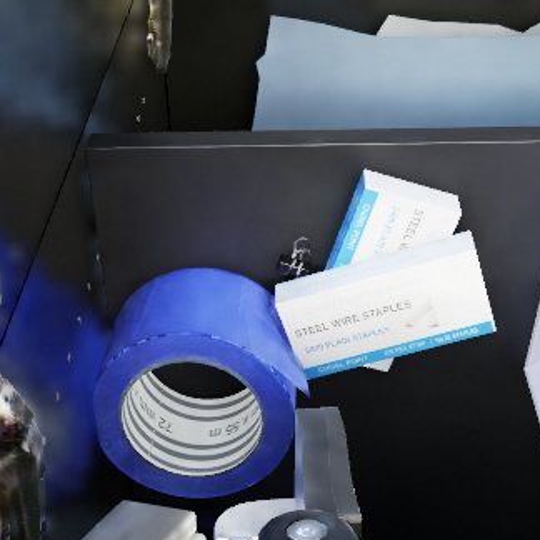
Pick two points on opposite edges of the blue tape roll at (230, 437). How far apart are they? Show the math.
Actual span ≈ 13.3 cm
Edge pixels: (167, 492), (240, 275)
Apparent span = sqrt((240 - 167)^2 + (492 - 275)^2) = 229 px
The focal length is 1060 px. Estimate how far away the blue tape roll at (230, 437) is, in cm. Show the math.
Depth = focal length * actual span / apparent span = 1060 * 13.3 / 229 = 61.6 cm
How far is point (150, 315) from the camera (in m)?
0.58
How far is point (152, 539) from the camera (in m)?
0.12
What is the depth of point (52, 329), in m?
0.50
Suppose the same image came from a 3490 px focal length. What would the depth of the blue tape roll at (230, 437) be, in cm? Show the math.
Depth = focal length * actual span / apparent span = 3490 * 13.3 / 229 = 202.7 cm
